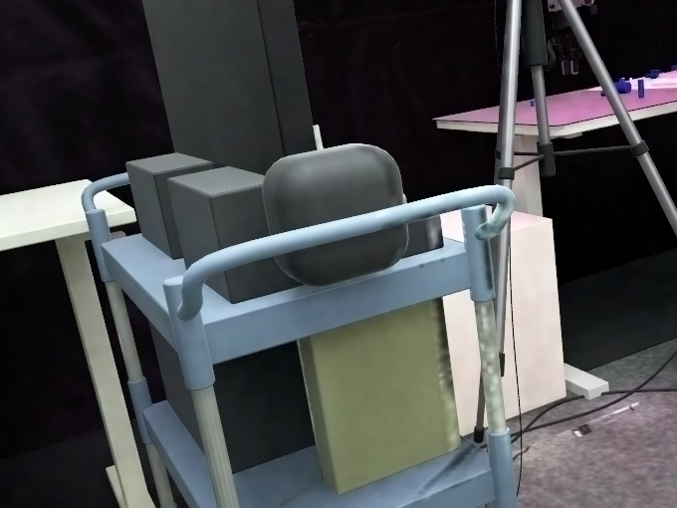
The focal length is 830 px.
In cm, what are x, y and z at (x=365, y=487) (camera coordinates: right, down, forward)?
(3.8, 32.2, 113.4)

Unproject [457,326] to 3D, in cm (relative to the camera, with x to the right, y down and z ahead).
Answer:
(29.2, 17.8, 201.8)

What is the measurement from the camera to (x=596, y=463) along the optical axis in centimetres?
185.7

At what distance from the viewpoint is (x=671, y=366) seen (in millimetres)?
2286

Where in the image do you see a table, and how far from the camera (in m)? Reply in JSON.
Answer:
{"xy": [45, 215], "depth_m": 1.612}

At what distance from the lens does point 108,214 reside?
1527 mm

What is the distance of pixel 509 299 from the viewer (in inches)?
81.39

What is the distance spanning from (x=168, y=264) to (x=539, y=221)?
3.721 ft

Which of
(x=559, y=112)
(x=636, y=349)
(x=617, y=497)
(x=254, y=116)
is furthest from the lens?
(x=636, y=349)

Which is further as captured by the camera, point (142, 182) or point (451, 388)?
point (142, 182)

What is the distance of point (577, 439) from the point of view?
1.98 m

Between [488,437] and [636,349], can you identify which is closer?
[488,437]

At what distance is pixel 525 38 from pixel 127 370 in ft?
3.06

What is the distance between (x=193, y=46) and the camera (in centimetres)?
117.4

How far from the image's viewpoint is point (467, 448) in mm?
1190

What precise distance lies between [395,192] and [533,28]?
0.73 meters

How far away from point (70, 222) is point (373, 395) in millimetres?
691

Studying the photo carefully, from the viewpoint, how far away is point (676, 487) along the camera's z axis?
1.71 meters
